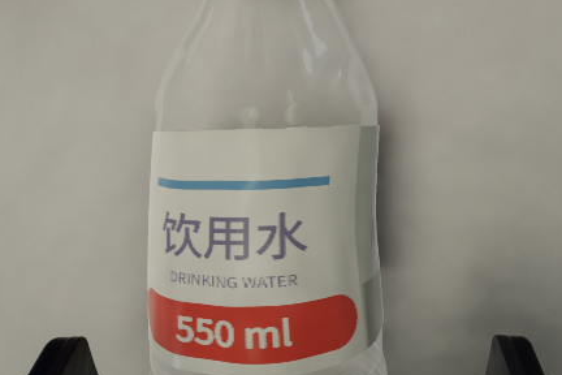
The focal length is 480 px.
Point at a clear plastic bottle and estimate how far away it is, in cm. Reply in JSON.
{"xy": [271, 179], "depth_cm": 10.4}
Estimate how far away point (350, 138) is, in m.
0.113
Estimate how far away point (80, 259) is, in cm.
17.0
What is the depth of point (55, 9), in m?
0.164
